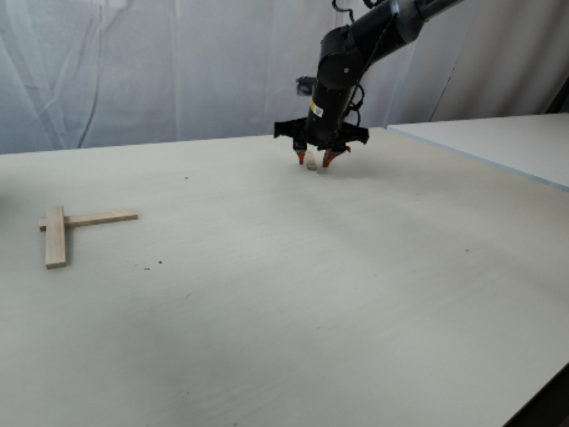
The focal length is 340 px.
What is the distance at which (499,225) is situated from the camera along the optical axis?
570mm

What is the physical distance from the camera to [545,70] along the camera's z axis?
1.809 meters

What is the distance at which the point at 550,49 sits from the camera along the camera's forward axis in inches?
68.94

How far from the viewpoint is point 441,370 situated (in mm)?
292

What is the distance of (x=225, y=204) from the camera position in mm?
510

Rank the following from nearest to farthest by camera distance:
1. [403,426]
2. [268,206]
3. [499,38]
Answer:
[403,426] → [268,206] → [499,38]

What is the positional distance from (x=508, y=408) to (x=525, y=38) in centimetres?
177.5

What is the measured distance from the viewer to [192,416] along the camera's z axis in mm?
223

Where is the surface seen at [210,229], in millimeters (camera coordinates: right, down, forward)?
(-99, 22, 441)

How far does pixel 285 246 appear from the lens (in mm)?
429

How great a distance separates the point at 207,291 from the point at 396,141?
78.3 centimetres

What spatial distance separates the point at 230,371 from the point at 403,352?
153 mm

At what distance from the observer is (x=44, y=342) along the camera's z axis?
0.255m

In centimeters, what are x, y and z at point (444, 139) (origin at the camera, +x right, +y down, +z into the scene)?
(45.0, -20.6, 103.6)

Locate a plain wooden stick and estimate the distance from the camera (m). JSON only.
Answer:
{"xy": [56, 255], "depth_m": 0.338}

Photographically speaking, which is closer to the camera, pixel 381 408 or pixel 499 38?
pixel 381 408

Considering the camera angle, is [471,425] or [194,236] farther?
[194,236]

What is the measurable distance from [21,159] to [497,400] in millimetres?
714
